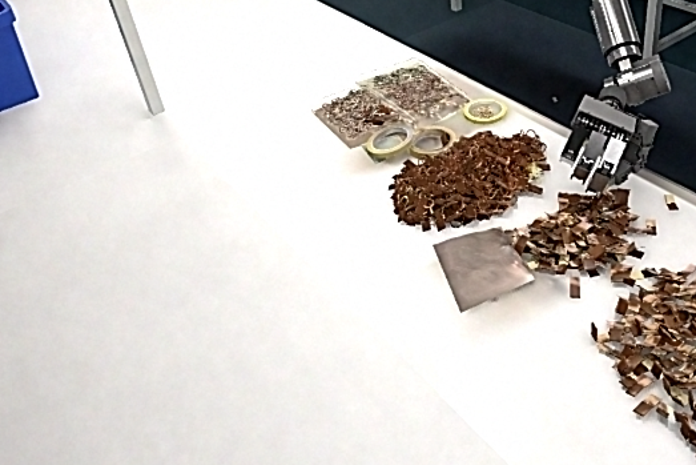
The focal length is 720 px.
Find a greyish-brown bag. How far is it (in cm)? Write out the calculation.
Position in the image: (491, 260)
Edges: (447, 278), (515, 250)
Apparent size = √((515 − 447)² + (278 − 250)²) = 74 px
True size ≈ 11.8 cm
Depth = focal length × true size ÷ apparent size = 720 × 11.8 ÷ 74 = 114.8 cm
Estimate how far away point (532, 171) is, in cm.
132.8
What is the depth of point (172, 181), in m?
1.424
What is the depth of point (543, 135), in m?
1.441
